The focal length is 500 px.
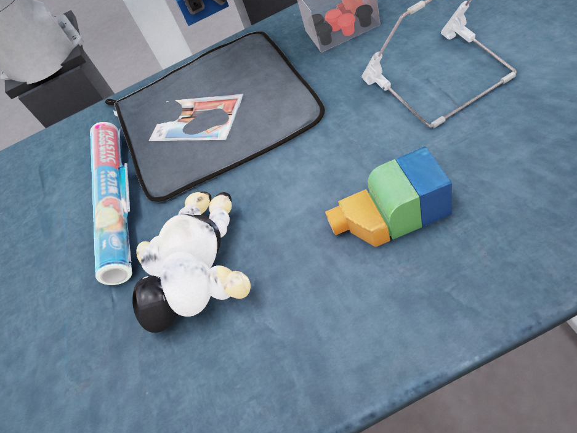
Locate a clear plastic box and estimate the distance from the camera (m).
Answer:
(332, 2), 0.765 m

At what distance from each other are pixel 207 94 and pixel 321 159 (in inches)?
10.26

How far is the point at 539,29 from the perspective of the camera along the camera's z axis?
0.724 m

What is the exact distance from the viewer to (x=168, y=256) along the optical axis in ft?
1.872

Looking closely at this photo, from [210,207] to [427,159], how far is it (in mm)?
275

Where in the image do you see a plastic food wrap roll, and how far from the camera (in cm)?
(108, 160), 75.1 cm

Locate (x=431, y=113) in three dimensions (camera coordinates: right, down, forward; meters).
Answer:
(0.197, -0.142, 0.689)

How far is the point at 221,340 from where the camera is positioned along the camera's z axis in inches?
22.72

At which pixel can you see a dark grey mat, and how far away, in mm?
(167, 174), 749 mm

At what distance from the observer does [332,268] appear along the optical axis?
592 millimetres

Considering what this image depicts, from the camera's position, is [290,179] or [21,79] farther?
[21,79]

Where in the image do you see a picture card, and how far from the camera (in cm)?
(165, 131), 80.8 cm

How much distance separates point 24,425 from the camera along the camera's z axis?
581 mm

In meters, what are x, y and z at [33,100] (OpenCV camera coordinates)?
(-0.525, -0.240, 1.017)

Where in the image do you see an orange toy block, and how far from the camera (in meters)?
(366, 216), 0.584 meters

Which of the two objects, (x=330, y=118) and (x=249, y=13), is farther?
(x=249, y=13)

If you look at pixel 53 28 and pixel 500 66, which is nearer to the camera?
pixel 500 66

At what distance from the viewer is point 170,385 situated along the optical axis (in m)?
0.562

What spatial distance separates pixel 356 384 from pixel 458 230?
0.212 metres

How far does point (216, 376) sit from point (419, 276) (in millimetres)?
253

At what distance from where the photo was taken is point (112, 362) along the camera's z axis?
599 millimetres

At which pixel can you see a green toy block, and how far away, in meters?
(401,217), 0.562 meters

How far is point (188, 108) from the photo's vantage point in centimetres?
82.5
